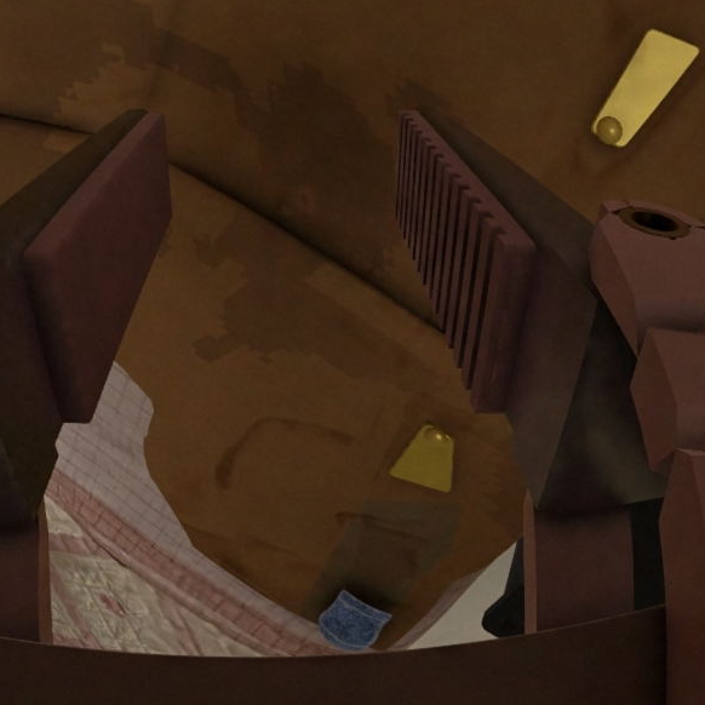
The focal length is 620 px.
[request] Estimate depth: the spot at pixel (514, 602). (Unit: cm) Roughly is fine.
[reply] Estimated at 45 cm.
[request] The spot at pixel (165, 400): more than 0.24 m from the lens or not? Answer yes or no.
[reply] yes
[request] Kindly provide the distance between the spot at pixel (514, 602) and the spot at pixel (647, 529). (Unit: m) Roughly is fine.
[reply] Somewhere around 0.12 m.
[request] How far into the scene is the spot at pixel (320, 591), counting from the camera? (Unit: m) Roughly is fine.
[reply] Around 0.34 m.
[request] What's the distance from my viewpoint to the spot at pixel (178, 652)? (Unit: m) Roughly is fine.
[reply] Roughly 0.44 m.
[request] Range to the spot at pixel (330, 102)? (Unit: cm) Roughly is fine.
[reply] I'd estimate 23 cm.
